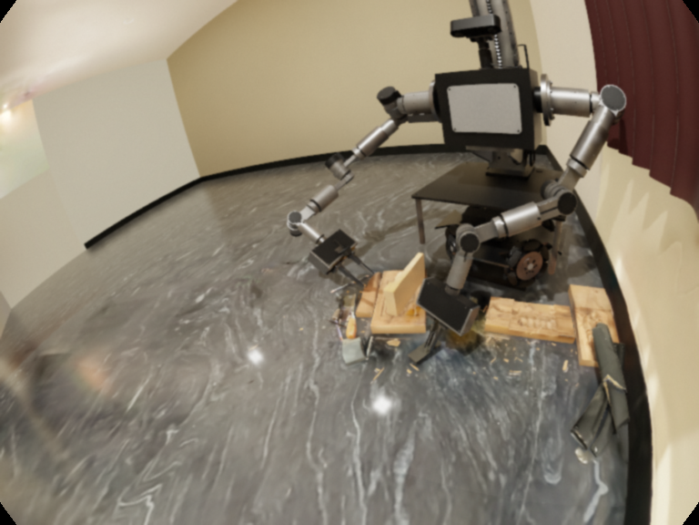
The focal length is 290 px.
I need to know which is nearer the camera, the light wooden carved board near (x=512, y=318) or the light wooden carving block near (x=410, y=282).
The light wooden carved board
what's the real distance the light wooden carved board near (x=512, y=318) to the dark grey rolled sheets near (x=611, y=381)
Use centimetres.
About 37 centimeters
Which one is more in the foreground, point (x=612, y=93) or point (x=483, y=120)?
Point (x=612, y=93)
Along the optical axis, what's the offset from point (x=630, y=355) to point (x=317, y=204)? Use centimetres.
About 52 centimeters
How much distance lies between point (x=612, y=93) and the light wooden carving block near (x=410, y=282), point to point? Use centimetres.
About 84 centimeters
